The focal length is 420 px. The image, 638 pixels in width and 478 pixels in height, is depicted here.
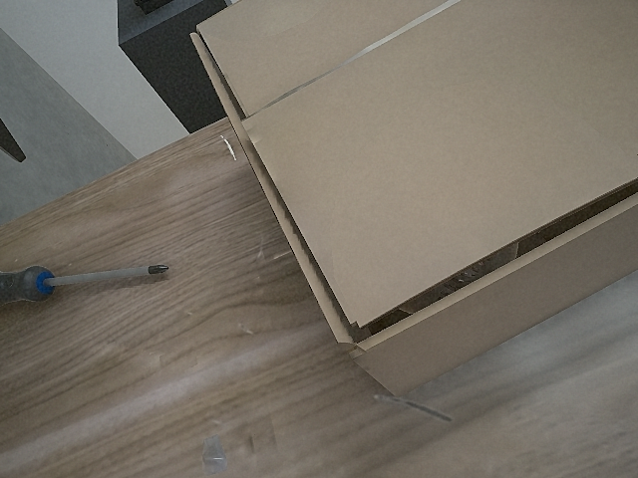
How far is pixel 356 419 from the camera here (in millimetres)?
209

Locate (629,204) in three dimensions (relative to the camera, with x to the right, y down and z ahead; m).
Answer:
(0.088, -0.010, 0.118)

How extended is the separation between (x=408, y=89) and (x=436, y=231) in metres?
0.06

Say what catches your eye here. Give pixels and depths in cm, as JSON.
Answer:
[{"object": "screwdriver", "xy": [16, 287], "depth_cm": 30.2}]

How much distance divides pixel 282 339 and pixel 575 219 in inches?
6.83

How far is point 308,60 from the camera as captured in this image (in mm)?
189

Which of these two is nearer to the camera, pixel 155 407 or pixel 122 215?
pixel 155 407

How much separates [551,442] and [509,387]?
0.03m

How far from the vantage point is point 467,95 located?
15.0cm

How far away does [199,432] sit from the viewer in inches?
9.09

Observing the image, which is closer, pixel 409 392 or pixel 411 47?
pixel 411 47

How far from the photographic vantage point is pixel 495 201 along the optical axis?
12.6 cm

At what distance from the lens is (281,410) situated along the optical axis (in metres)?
0.22

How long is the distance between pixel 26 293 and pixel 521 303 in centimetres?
32.2

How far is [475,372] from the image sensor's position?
0.20 meters

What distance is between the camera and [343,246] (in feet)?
0.45

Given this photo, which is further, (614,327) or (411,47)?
(614,327)

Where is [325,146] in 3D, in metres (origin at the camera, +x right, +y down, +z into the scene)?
(0.002, -0.035, 0.157)
